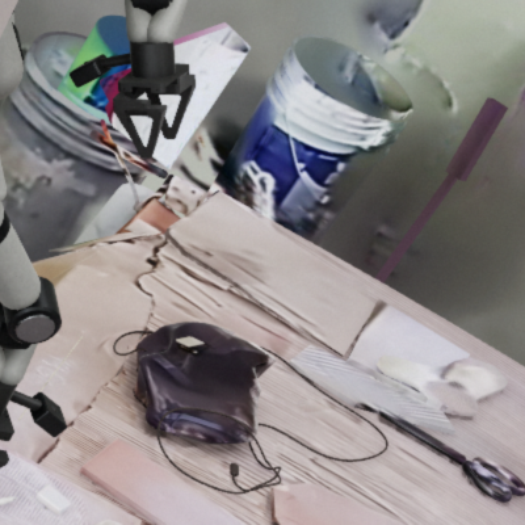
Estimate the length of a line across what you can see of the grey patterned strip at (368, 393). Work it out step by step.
Physical size ≈ 23.8 cm
Edges: (295, 356), (441, 431)
Size in pixels = √((441 - 295)² + (431 - 356)²) = 164 px
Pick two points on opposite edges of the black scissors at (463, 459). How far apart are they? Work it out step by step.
Physical size ≈ 22.9 cm
Edges: (384, 407), (518, 496)
Size in pixels = √((518 - 384)² + (496 - 407)²) = 161 px
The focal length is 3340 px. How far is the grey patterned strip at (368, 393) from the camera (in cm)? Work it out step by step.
Depth = focal length · physical size / size in pixels = 3340 · 23.8 / 164 = 484.7 cm
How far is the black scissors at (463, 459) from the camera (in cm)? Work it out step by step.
Depth = focal length · physical size / size in pixels = 3340 · 22.9 / 161 = 475.1 cm
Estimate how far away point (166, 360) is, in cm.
448.8
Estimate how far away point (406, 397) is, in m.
4.833
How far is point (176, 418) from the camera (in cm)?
443.4
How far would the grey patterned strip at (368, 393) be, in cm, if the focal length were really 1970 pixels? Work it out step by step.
Depth = focal length · physical size / size in pixels = 1970 · 23.8 / 164 = 285.9 cm
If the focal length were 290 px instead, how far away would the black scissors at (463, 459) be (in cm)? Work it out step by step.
Depth = focal length · physical size / size in pixels = 290 · 22.9 / 161 = 41.2 cm
